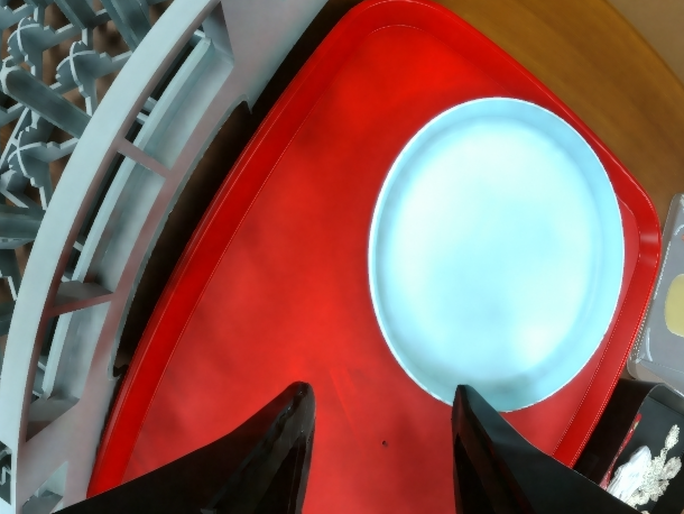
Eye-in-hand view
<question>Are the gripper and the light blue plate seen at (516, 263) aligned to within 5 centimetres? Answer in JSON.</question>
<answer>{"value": false}</answer>
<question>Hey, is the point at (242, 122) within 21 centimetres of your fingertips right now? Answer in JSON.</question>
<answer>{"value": true}</answer>
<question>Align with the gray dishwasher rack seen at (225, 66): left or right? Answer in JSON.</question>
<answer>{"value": "left"}</answer>
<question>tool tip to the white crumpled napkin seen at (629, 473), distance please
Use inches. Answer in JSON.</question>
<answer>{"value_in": 13.3}</answer>
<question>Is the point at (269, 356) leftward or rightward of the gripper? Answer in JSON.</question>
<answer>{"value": "left"}</answer>
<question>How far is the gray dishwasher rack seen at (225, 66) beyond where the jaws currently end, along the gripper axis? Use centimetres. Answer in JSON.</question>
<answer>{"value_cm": 6.8}</answer>
